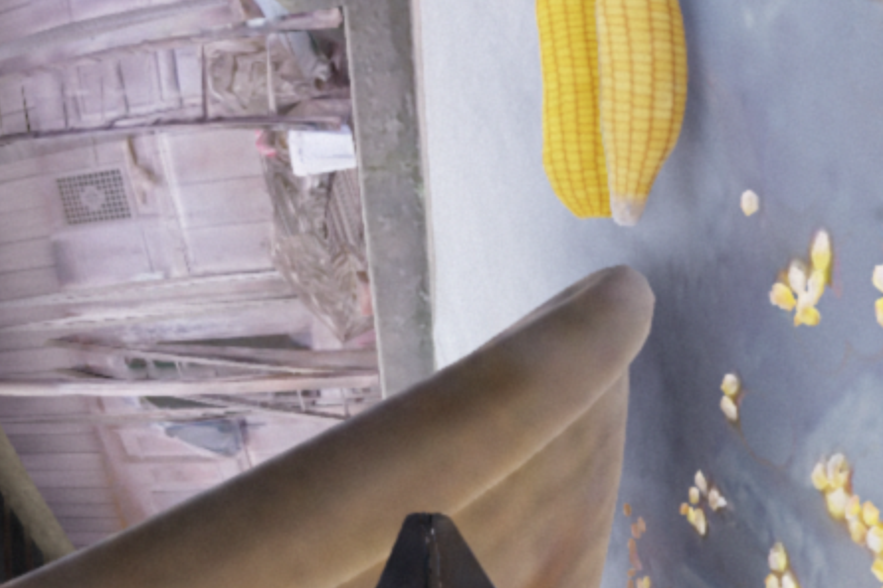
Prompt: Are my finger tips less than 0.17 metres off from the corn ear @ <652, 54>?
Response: Nope

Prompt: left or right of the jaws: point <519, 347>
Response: Right

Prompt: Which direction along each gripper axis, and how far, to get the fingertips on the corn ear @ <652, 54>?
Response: 0.109 metres right / 0.085 metres up / 0.181 metres forward

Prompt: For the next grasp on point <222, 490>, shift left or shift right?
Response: Left

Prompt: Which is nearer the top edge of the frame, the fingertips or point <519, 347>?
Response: Point <519, 347>

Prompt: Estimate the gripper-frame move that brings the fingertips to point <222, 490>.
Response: 0.044 metres left / 0.017 metres down / 0.033 metres forward

